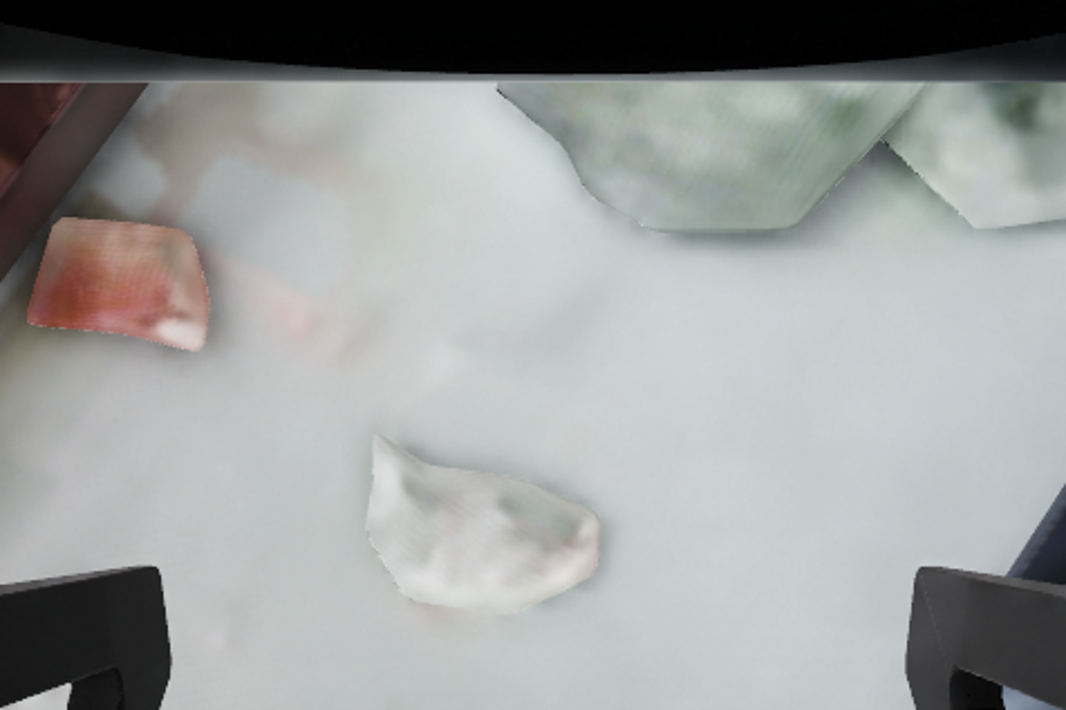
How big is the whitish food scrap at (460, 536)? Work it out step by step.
Physical span ≈ 5.3 cm
Edge pixels: (370, 509), (588, 576)
Span in pixels = √((588 − 370)² + (576 − 509)²) = 228 px
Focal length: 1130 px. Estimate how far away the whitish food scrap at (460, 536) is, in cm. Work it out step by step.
Depth = focal length × physical span ÷ span in pixels = 1130 × 5.3 ÷ 228 = 26.3 cm
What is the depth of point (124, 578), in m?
0.123
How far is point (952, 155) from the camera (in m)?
0.271
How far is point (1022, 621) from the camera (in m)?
0.105
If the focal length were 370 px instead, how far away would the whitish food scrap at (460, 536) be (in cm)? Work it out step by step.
Depth = focal length × physical span ÷ span in pixels = 370 × 5.3 ÷ 228 = 8.6 cm
